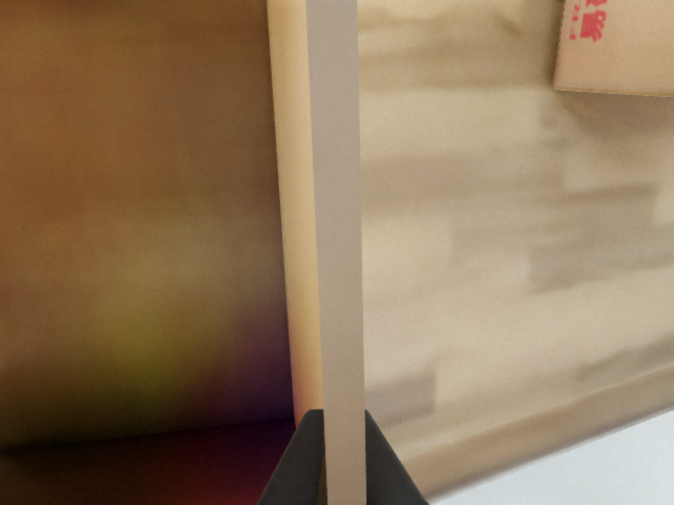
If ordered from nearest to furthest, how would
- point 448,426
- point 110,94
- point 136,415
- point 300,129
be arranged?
1. point 300,129
2. point 110,94
3. point 136,415
4. point 448,426

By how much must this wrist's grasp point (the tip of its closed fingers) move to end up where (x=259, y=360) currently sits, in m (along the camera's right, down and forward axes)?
(-0.077, 0.074, 0.486)

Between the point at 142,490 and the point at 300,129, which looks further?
the point at 142,490

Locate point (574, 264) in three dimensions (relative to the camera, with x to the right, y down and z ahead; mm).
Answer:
(360, 18, 909)

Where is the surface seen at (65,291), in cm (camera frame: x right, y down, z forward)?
(-24.6, 3.6, 54.4)

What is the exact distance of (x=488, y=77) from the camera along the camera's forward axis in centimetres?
74.0

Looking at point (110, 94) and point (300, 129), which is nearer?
point (300, 129)

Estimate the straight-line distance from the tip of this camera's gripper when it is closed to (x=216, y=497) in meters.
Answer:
0.454

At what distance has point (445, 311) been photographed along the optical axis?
2.680 feet

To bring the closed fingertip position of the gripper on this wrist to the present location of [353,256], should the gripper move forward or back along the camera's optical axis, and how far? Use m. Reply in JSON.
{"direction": "back", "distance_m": 0.050}

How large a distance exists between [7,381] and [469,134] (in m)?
0.578

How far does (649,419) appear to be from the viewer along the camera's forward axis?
3.145 ft

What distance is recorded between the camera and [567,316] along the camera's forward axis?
0.935 metres

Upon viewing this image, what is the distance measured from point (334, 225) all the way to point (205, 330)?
539mm

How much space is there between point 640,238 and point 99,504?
2.822 feet

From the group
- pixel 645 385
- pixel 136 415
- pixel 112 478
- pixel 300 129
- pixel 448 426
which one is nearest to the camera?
pixel 300 129

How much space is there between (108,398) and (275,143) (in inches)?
11.68

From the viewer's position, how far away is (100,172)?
51.5 centimetres

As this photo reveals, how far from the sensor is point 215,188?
0.535 m

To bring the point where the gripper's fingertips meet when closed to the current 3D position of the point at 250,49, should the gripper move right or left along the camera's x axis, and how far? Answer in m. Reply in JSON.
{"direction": "left", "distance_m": 0.073}

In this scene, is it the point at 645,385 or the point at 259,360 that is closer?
the point at 259,360

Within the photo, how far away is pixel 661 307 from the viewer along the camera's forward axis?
3.424 ft

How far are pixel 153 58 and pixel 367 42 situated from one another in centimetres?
25.4

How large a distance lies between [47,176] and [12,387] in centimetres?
21.0

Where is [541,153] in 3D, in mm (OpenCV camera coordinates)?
(279, -135, 815)

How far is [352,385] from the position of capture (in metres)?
0.064

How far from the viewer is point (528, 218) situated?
838 millimetres
